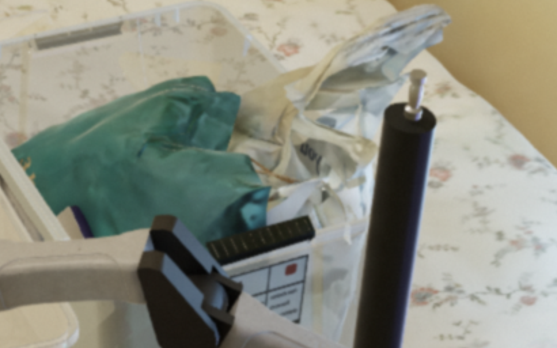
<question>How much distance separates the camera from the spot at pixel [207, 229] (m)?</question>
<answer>2.20 metres</answer>
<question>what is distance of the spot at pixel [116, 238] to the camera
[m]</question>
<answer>2.03 metres</answer>
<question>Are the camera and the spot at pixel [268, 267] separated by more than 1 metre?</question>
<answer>Yep</answer>
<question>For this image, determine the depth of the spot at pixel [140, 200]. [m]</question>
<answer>2.25 metres</answer>
